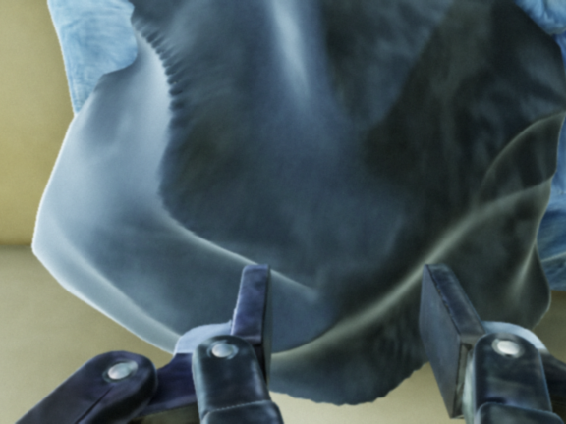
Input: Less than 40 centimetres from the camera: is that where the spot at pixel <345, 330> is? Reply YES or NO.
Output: YES.
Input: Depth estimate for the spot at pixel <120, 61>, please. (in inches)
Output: Around 9.0 inches.
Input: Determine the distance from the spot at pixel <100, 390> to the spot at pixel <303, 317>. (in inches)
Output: Around 3.4 inches.
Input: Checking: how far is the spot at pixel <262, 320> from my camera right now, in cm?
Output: Around 12.1 centimetres.
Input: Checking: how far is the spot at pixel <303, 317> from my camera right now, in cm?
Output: Around 17.6 centimetres.
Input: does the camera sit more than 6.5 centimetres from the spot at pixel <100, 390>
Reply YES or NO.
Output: YES.
